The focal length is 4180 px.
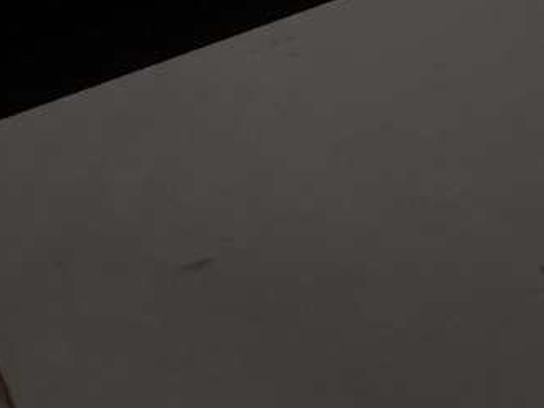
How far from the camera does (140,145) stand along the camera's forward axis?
630 millimetres

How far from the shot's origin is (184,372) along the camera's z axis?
0.568 meters

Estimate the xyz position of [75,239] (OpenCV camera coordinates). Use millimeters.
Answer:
(-28, 5, 602)

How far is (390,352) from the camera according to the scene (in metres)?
0.575

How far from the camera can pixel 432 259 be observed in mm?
600

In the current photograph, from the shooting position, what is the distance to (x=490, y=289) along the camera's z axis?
59.3cm

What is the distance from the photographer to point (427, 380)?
0.568 metres

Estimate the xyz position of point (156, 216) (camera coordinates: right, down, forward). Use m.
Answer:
(-0.017, 0.002, 0.609)

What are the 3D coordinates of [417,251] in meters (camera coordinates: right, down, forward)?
(0.021, 0.007, 0.602)

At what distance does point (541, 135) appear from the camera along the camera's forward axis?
0.638m

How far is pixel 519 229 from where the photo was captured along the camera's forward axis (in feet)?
1.999

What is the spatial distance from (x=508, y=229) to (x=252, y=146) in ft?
0.147

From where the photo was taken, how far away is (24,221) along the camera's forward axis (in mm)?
606
